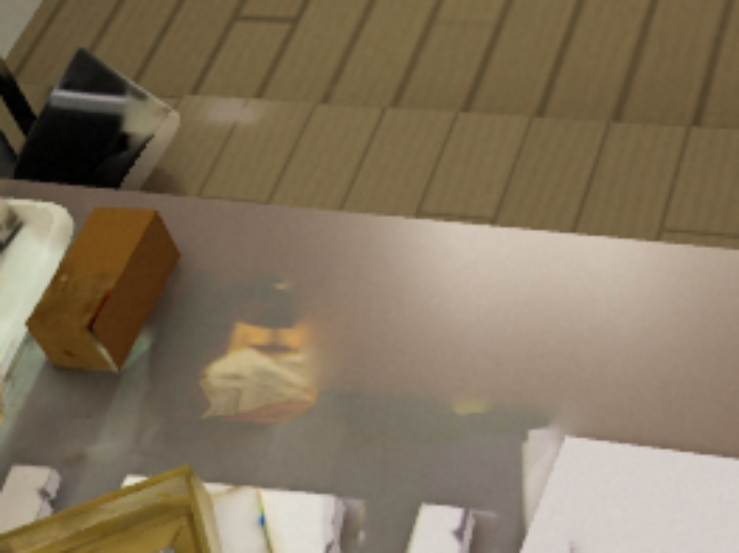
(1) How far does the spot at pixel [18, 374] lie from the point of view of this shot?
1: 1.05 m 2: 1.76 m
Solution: 2
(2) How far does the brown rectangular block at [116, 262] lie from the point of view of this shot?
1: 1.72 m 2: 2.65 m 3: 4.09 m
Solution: 1
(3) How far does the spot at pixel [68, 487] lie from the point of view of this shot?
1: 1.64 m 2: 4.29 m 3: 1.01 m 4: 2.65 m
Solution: 1
